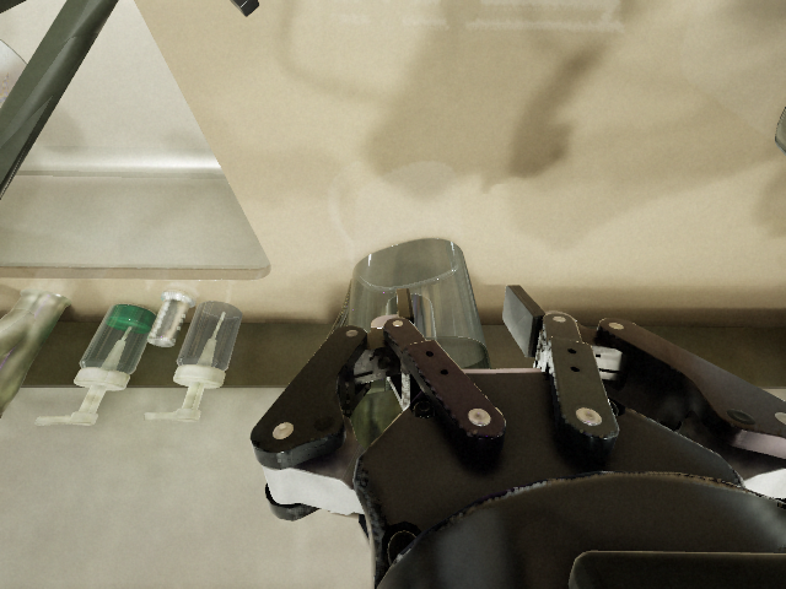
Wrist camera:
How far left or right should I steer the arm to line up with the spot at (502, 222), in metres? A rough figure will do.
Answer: Approximately 0.08m right.
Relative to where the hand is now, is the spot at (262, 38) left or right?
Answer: Going by the photo, left.
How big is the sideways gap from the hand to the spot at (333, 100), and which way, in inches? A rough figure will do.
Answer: 3in left, approximately.
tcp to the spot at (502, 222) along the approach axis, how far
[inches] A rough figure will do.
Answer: Close to 7in.
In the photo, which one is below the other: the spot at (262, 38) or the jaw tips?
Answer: In the photo, the jaw tips are below the spot at (262, 38).
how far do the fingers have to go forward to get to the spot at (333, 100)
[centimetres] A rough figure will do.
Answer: Close to 10cm.
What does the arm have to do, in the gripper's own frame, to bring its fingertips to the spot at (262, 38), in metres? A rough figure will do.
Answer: It's 0.12m left, 0.14m up and 0.08m forward in the gripper's frame.
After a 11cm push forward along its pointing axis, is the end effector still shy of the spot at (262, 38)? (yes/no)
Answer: No
